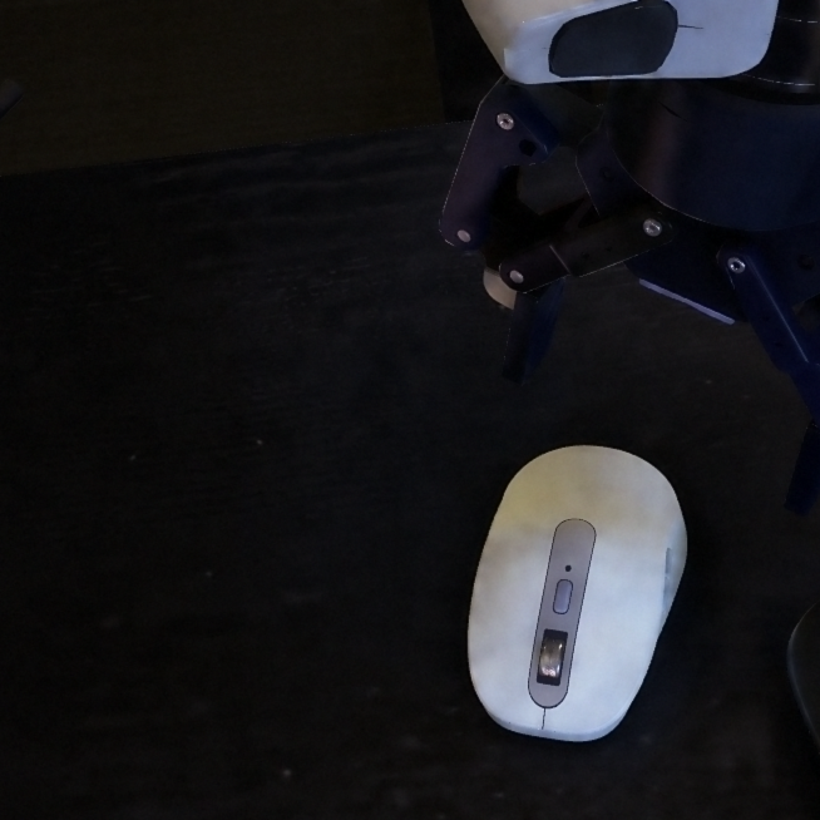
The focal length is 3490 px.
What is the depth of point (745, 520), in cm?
113.1
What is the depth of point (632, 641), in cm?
108.1
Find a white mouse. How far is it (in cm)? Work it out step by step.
Position in the image: (537, 637)
Edge pixels: (525, 734), (619, 450)
Apparent size = √((619 - 525)² + (734 - 450)²) = 299 px
Actual size ≈ 9.9 cm
Depth = focal length × actual size / apparent size = 3490 × 9.9 / 299 = 115.6 cm
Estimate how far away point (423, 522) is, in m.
1.136
